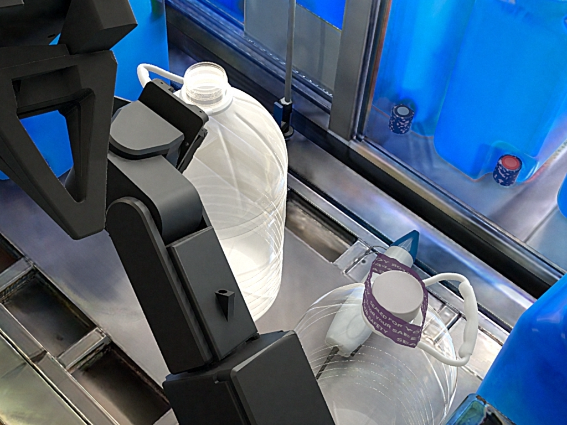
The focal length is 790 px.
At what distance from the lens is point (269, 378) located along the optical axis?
625 mm

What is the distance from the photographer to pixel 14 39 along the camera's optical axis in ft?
1.181

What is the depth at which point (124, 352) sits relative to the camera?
114.0cm

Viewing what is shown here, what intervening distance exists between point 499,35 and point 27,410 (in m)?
0.847

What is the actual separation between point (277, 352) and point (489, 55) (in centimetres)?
71.7

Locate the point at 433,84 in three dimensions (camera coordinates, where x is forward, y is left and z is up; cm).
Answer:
(133.0, -25.1, 21.4)

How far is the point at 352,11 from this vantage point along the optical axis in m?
1.168

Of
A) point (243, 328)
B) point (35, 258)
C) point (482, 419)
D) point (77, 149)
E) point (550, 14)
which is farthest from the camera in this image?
point (35, 258)

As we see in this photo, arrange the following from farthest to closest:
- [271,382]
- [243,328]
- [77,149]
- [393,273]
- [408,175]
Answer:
[408,175]
[393,273]
[243,328]
[271,382]
[77,149]

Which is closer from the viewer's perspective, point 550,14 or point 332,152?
point 550,14

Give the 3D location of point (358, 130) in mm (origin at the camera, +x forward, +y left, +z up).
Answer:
(1344, -127, 139)

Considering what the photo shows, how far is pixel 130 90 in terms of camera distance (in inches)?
52.18

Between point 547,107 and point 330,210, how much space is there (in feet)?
1.244

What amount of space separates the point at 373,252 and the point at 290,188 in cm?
19.2

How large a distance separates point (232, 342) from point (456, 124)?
30.74 inches

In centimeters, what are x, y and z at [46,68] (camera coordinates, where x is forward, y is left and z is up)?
(32.7, 9.8, 5.9)

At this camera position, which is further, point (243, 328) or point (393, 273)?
point (393, 273)

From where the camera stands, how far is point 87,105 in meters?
0.350

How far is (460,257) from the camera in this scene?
1275mm

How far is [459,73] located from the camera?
1250 mm

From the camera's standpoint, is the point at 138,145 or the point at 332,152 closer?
the point at 138,145

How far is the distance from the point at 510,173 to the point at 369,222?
0.247 meters

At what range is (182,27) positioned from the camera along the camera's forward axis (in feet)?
4.988
